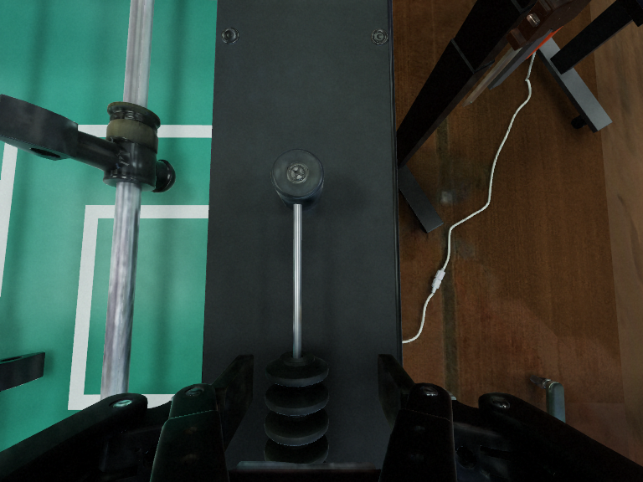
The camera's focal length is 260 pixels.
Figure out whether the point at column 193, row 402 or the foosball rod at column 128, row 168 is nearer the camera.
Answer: point at column 193, row 402
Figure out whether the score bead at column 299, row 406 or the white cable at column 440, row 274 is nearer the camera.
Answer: score bead
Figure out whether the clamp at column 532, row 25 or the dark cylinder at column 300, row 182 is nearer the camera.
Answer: dark cylinder
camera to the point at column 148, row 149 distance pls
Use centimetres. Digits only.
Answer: 19.9
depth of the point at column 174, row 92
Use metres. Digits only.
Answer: 0.287
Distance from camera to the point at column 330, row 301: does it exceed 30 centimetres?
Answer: no
